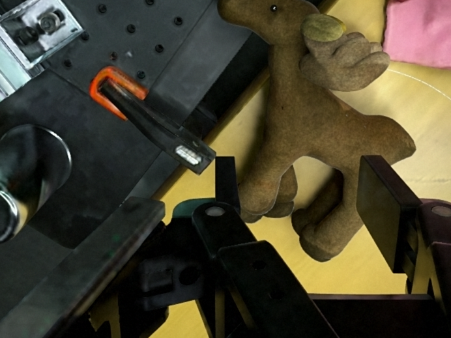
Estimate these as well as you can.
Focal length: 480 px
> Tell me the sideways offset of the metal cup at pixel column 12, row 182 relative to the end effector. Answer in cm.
16.6 centimetres left.
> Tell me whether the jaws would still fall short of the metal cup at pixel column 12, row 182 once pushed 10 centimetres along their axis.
Yep.
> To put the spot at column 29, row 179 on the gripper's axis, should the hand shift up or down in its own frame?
Down.
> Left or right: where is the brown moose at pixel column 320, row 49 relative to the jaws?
Right.
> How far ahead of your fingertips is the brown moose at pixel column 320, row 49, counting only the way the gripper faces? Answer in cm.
Around 15.0 centimetres.
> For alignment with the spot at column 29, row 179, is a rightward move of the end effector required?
Nope.
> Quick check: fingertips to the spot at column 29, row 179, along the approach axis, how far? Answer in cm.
Around 15.4 centimetres.
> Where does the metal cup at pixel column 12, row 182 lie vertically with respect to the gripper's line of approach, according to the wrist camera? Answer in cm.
7.0 centimetres down.
